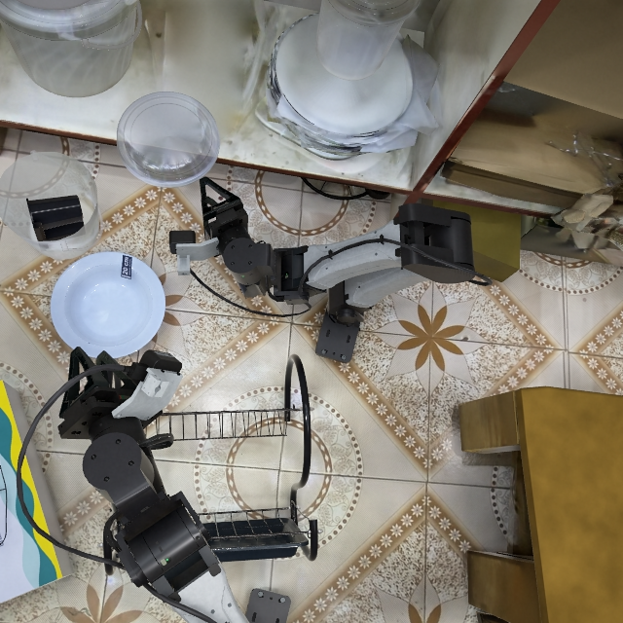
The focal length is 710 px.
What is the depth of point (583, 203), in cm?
117.7
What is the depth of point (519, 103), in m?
1.014
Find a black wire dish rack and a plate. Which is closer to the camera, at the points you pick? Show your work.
Black wire dish rack: pixel (255, 546), depth ≈ 104.9 cm
Plate: pixel (108, 302), depth ≈ 131.5 cm
Depths: 104.9 < 131.5
Closer to the camera: black wire dish rack
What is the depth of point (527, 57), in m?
0.992
